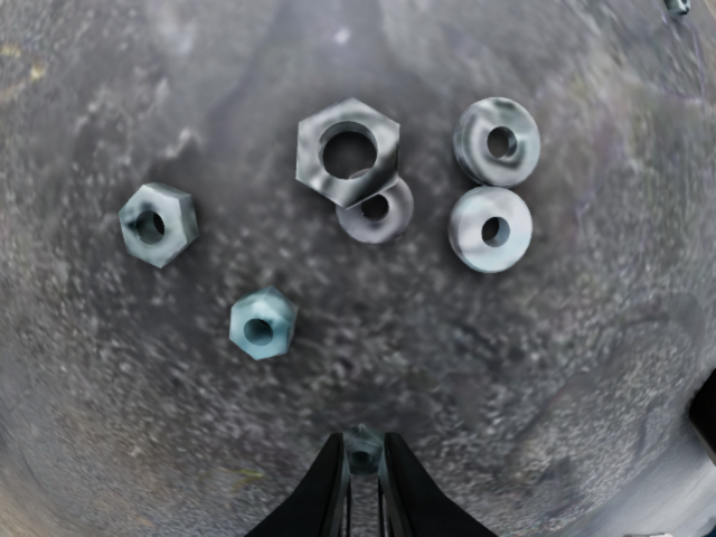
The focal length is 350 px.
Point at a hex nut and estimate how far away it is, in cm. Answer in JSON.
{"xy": [278, 340], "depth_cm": 8.6}
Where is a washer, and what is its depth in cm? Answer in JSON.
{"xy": [465, 226], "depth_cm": 8.1}
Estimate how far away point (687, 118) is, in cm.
7.6
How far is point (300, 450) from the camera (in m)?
0.116
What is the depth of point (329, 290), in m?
0.094
